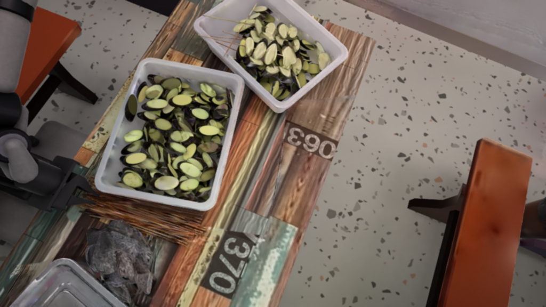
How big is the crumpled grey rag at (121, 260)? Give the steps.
Actual size: about 15.0 cm
Edges: (103, 228), (139, 292)
Size in the image = sqrt((139 - 103)^2 + (292 - 228)^2) = 73 px
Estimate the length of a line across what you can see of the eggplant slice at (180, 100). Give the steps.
Actual size: about 5.1 cm
Edges: (168, 100), (191, 100)
Size in the image = 191 - 168 = 23 px
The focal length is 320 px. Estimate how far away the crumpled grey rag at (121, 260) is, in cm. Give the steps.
Distance from the camera = focal length * actual size / size in the image = 320 * 15.0 / 73 = 65.8 cm
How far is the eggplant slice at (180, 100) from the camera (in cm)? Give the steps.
Distance from the camera = focal length * actual size / size in the image = 320 * 5.1 / 23 = 71.0 cm
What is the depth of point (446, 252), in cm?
120.5
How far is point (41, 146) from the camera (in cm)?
123.3
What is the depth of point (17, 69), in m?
0.502
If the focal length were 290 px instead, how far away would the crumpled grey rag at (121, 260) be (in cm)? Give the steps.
Distance from the camera = focal length * actual size / size in the image = 290 * 15.0 / 73 = 59.6 cm
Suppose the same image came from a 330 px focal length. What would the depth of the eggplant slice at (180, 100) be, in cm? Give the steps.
Distance from the camera = focal length * actual size / size in the image = 330 * 5.1 / 23 = 73.2 cm
